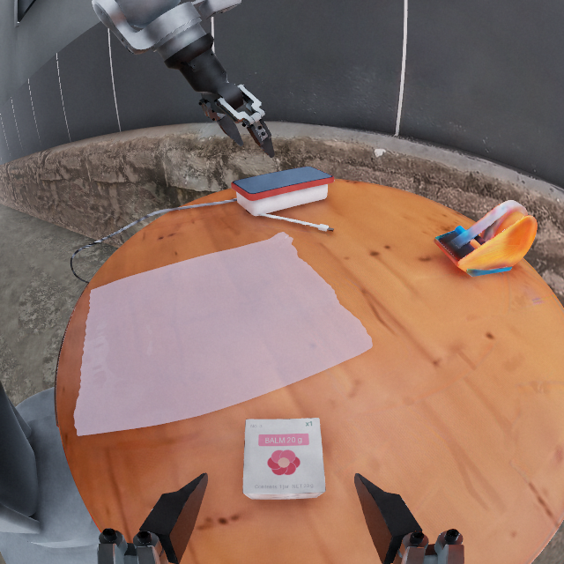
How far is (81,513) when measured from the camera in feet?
0.740

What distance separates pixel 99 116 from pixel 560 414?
6.069 feet

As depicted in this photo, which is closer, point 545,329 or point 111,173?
point 545,329

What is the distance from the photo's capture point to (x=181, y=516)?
0.258ft

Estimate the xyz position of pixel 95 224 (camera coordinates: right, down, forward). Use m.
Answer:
(-1.162, -0.360, 1.421)

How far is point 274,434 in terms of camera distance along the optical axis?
138mm

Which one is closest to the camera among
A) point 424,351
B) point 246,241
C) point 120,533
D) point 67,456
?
point 120,533

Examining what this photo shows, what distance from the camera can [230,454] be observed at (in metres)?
0.162

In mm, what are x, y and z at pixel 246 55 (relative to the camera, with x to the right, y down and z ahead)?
(-117, -741, 686)

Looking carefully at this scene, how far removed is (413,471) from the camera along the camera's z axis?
0.146 metres

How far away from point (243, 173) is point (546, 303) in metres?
0.863

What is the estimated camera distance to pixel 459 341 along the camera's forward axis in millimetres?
231

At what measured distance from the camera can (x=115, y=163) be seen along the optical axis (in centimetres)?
106.5

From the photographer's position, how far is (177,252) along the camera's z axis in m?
0.345

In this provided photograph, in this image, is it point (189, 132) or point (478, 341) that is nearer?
point (478, 341)

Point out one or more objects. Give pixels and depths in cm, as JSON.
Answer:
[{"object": "white power bank", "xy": [295, 196], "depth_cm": 42.9}, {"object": "orange tape dispenser", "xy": [469, 253], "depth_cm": 29.2}, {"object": "pale pink sheet", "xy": [234, 316], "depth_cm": 25.8}, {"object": "small white box", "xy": [268, 459], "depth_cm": 12.7}, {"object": "red cased phone", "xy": [299, 177], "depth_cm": 44.0}]

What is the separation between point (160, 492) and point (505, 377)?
307 millimetres

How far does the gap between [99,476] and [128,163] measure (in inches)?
49.40
